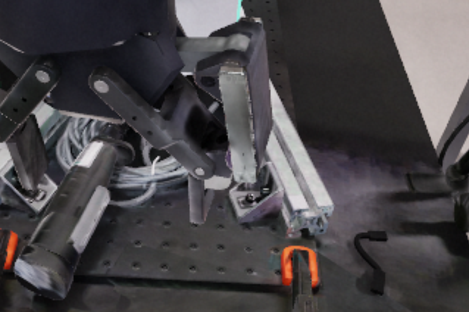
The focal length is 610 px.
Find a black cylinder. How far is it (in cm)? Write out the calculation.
Pixel: (88, 203)
Opposite edges: (54, 194), (101, 217)
Span in the image = √((101 − 54)² + (217 − 194)²) = 52 px
Real span ≈ 4.7 cm
Distance = focal length × real span ÷ span in the image = 610 × 4.7 ÷ 52 = 55.1 cm
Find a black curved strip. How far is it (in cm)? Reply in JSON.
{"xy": [378, 284], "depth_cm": 54.4}
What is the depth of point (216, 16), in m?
0.632
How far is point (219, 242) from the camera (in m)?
0.561
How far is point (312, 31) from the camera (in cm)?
84.1
